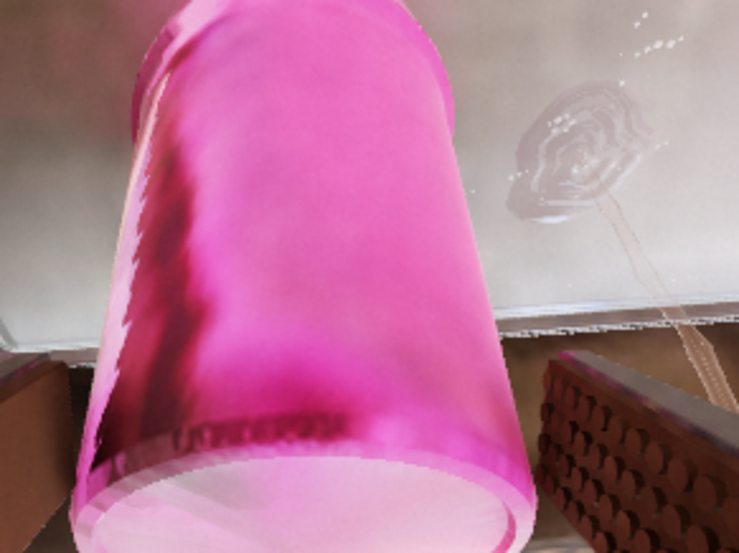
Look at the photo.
Give me the depth of the pink cup located at (283, 358). (in mm)
Answer: 80 millimetres.
Give me the depth of the spot at (318, 257). (in mm)
Answer: 94 millimetres.
Give me the depth of the spot at (410, 480). (in mm)
Answer: 86 millimetres.
Give me the depth of the spot at (450, 112). (in mm)
Answer: 181 millimetres.
